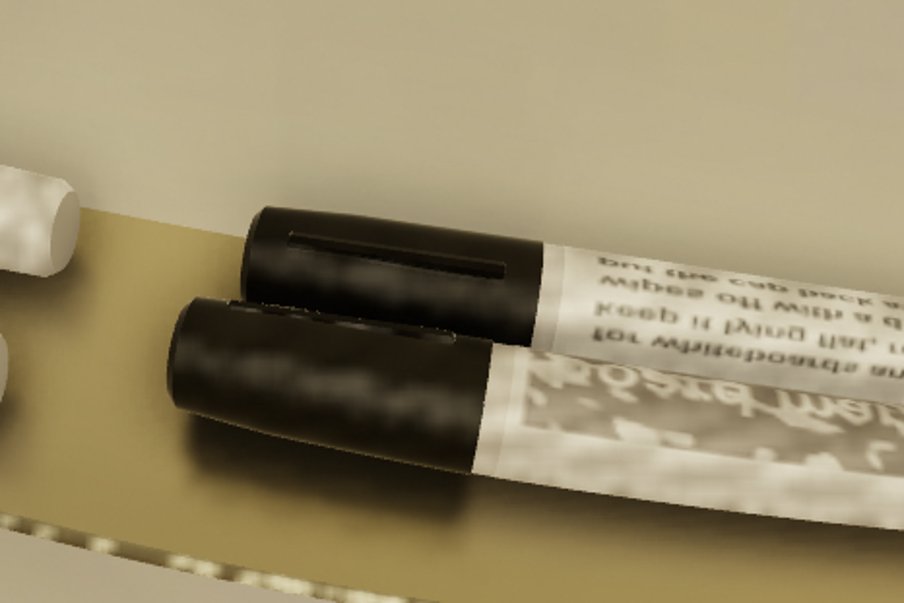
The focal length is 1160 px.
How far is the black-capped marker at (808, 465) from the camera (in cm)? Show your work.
Real span ≈ 1.7 cm
Opposite edges: (800, 519), (819, 393)
Apparent span = √((819 - 800)² + (519 - 393)²) = 127 px
Depth = focal length × real span / apparent span = 1160 × 1.7 / 127 = 15.5 cm
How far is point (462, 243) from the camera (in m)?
0.159
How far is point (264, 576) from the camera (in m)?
0.136
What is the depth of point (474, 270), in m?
0.155
